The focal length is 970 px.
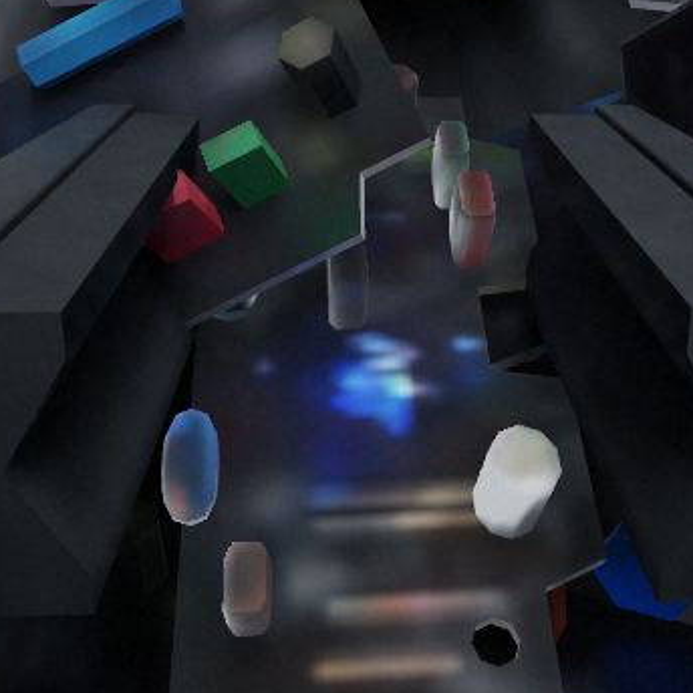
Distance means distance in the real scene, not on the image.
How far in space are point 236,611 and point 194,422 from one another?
0.017m

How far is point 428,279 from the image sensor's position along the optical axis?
0.363ft

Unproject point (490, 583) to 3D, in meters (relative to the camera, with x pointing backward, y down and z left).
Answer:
(-0.091, 0.021, -0.013)

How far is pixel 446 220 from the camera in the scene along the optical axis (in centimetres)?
11.6

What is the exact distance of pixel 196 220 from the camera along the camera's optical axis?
0.095 metres

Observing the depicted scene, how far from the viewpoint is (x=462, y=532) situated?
0.094m

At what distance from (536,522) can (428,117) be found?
5.7 centimetres

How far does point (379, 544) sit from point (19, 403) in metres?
0.044

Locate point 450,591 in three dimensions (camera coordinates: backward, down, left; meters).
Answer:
(-0.091, 0.022, -0.010)

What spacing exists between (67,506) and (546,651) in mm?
45

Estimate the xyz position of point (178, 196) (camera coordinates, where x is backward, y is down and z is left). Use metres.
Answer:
(-0.091, -0.014, 0.016)

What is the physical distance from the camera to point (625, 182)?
8.0 centimetres

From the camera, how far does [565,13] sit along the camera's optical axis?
166mm

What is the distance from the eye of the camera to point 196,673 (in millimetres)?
87

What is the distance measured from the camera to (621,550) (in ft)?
0.316

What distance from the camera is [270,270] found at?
0.096 metres
